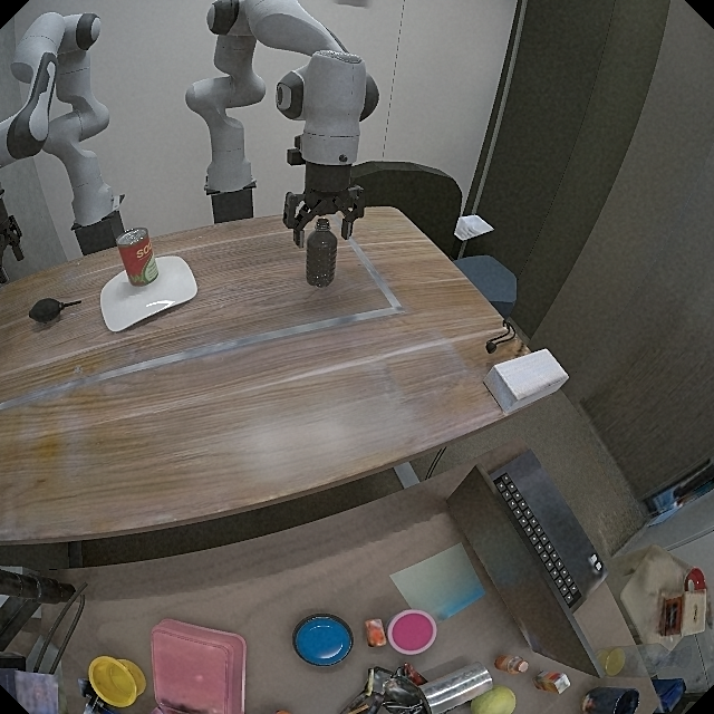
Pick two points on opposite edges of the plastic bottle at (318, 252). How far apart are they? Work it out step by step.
Real size ≈ 5.7 cm
Edges: (305, 252), (336, 252)
Size in the image = 336 - 305 = 31 px
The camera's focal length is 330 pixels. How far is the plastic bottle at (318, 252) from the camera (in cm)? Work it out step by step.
Distance = focal length × real size / size in the image = 330 × 5.7 / 31 = 60.7 cm
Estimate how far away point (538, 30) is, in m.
1.01
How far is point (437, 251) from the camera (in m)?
0.80
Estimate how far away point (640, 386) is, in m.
1.20
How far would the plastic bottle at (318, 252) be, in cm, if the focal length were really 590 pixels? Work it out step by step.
Distance = focal length × real size / size in the image = 590 × 5.7 / 31 = 108.5 cm
